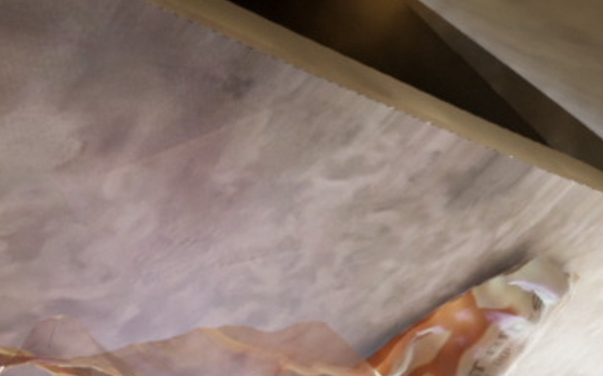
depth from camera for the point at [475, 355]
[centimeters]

36.8 cm

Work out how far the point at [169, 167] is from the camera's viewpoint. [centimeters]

21.4 cm

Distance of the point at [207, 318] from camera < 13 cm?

no

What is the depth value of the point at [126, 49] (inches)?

7.1 in

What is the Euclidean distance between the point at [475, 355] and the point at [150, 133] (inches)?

8.4 in

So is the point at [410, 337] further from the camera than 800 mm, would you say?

no

